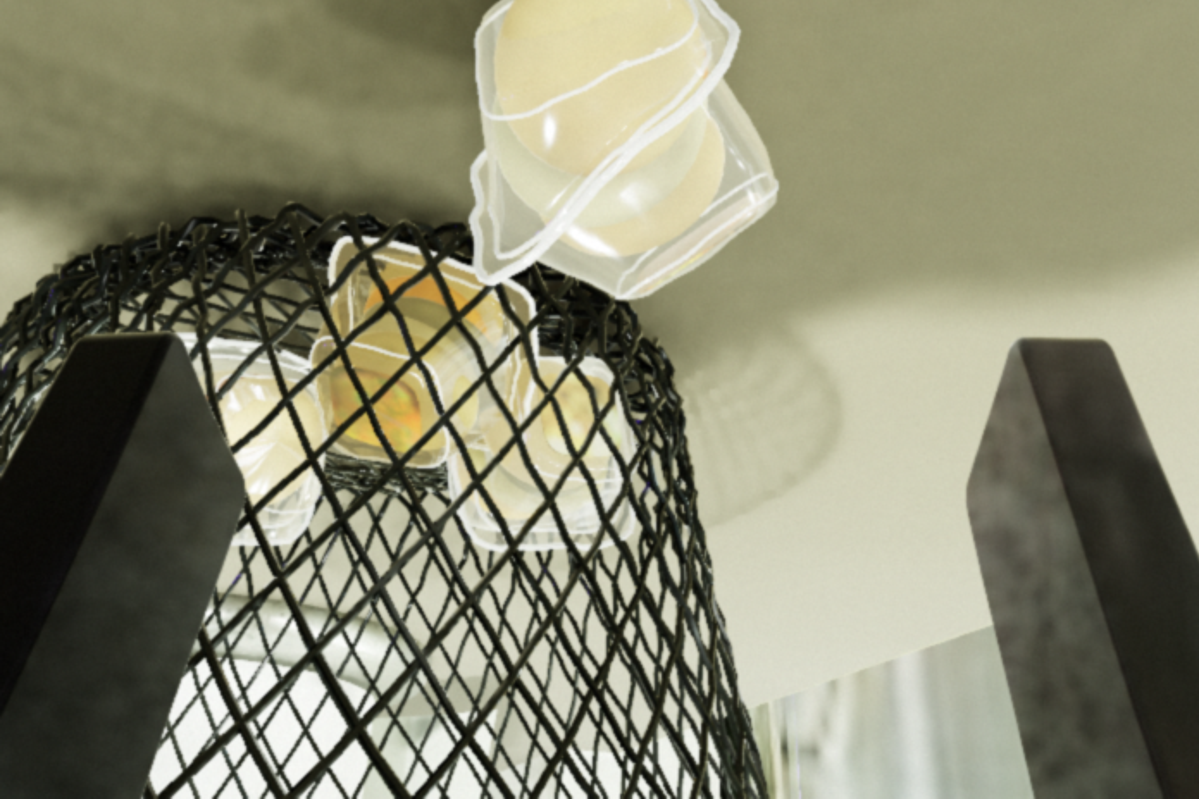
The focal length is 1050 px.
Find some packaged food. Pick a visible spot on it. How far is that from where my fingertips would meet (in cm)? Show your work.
Where the fingertips would meet: pixel (602, 360), depth ≈ 9.2 cm
Packaged food: pixel (581, 148), depth ≈ 11.6 cm
Ahead = object depth - fingertip depth = 11.6 - 9.2 = 2.4 cm
Right of the fingertips ≈ -0.4 cm
Down from the fingertips ≈ -2.2 cm
Distance = √(ahead² + right² + down²) = √(2.4² + (-0.4)² + (-2.2)²) = 3.3 cm
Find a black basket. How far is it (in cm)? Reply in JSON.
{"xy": [14, 326], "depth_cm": 18.3}
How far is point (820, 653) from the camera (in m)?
0.455
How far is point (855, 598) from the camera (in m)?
0.383
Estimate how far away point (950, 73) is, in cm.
15.3
